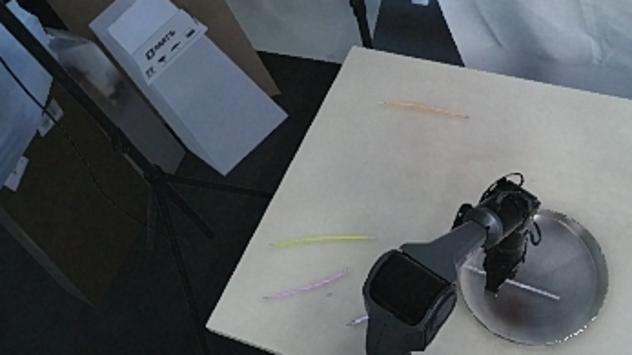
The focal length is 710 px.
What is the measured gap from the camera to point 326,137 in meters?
1.518

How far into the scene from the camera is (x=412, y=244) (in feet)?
2.816

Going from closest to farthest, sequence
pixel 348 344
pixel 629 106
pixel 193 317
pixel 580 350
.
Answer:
1. pixel 580 350
2. pixel 348 344
3. pixel 629 106
4. pixel 193 317

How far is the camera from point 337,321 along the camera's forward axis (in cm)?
129.9

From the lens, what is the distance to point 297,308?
4.375 feet

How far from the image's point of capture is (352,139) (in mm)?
1499

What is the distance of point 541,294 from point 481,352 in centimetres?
14.8

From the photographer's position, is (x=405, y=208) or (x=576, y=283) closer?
(x=576, y=283)

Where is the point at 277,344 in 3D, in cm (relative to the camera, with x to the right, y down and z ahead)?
(-6.7, 30.1, 130.7)

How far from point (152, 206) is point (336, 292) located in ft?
2.417

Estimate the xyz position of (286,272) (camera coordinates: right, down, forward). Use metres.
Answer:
(-0.053, 0.180, 1.378)

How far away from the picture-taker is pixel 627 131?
133.9 cm

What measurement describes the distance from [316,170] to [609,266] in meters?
0.607

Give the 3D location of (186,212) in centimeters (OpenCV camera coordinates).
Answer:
(-31.5, 8.5, 180.8)

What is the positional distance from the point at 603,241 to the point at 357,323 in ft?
1.535

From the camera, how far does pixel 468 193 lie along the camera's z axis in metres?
1.361

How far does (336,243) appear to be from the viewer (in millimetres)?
1383

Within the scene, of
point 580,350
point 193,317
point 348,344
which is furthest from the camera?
point 193,317

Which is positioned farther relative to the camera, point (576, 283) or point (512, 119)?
point (512, 119)

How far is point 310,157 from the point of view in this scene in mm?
1502

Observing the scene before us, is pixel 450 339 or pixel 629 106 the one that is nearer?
pixel 450 339

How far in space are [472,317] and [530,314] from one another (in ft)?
0.332

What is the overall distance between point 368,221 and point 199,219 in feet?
2.019
